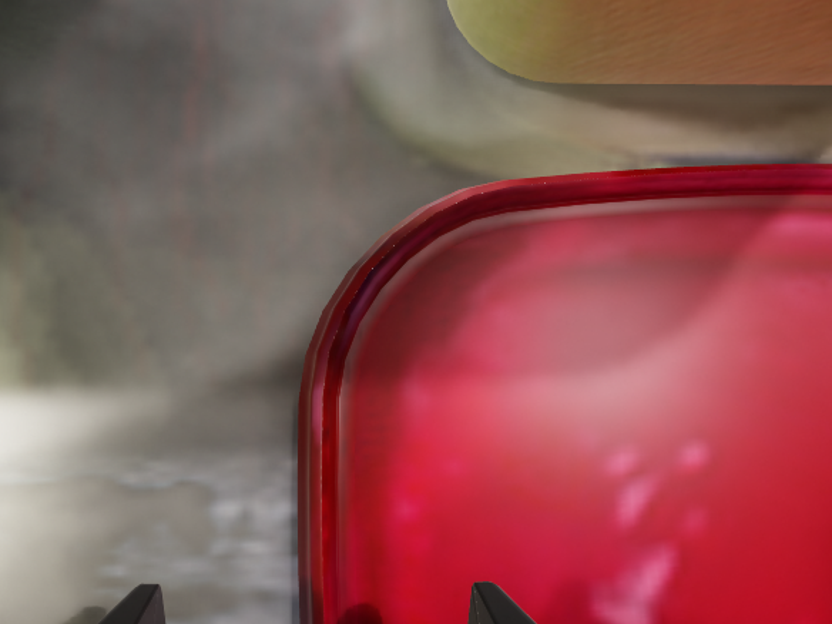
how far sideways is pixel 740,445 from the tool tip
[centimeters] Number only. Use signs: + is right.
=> +7.9
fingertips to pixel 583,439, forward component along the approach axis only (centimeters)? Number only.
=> 3.9
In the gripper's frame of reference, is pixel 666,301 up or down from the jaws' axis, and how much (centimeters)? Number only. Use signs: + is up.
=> +2.5
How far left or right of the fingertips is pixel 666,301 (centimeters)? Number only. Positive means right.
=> +6.8
